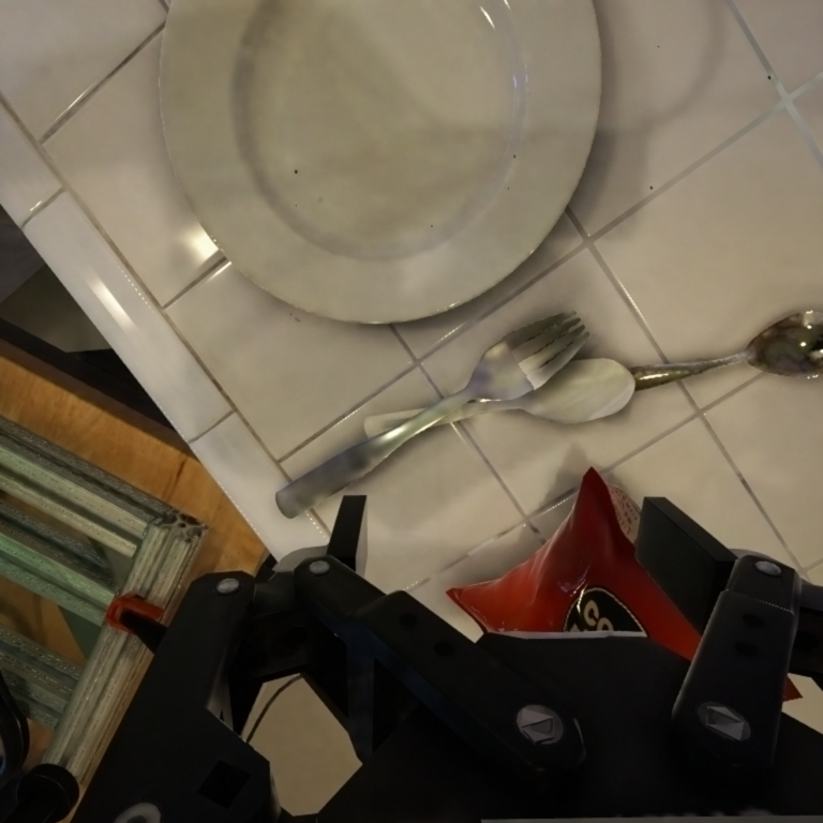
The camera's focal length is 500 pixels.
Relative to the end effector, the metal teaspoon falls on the right.
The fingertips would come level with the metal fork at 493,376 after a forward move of 117 millimetres.
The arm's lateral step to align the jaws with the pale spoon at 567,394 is 58 millimetres to the right.
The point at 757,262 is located 206 millimetres from the end effector's fingertips.
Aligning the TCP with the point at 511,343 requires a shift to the right.
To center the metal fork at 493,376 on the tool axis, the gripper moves 18 millimetres to the right and 19 millimetres up.
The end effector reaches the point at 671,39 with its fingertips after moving 100 millimetres to the right, 185 millimetres up and 129 millimetres forward.
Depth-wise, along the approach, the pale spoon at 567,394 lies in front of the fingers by 112 millimetres.
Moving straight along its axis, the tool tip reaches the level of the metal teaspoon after 103 millimetres.
